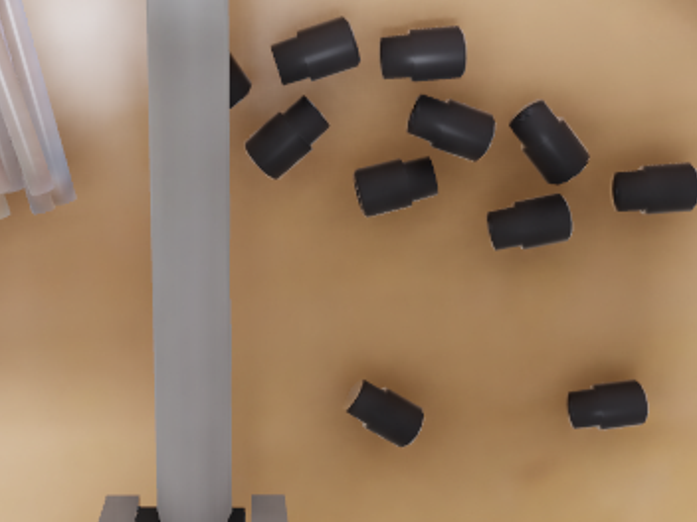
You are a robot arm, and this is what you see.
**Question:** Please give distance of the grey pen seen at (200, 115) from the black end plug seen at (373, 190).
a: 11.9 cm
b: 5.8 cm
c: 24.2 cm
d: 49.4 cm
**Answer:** b

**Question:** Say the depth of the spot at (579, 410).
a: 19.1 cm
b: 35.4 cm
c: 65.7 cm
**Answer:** a

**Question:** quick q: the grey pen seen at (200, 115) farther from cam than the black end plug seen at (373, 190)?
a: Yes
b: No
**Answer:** b

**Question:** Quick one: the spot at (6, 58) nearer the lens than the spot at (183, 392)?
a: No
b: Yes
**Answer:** a

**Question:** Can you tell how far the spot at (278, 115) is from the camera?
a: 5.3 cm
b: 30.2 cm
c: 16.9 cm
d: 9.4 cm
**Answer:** c

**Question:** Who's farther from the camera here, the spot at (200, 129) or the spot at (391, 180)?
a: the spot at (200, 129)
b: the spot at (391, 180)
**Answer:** b

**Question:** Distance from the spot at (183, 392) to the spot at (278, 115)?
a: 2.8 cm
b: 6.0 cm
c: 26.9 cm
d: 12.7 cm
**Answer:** b

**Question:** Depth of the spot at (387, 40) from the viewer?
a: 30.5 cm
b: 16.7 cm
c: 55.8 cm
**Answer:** b

